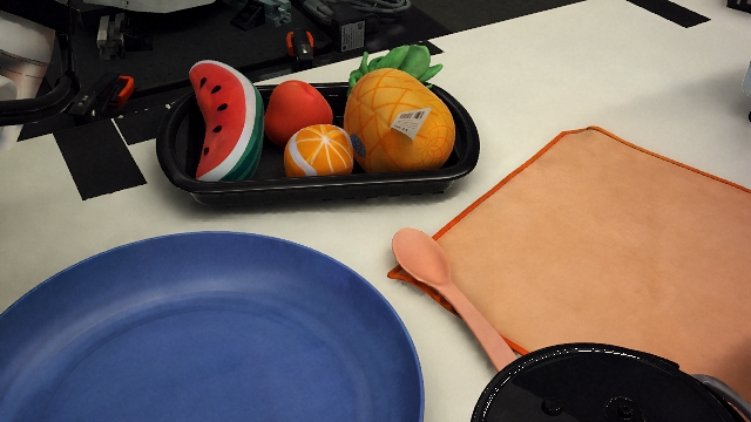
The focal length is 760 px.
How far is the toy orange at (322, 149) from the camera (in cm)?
59.0
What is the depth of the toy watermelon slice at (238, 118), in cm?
59.0
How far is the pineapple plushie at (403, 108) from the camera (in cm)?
60.0
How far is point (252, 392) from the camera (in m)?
0.441
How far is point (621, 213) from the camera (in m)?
0.592
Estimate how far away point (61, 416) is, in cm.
42.2
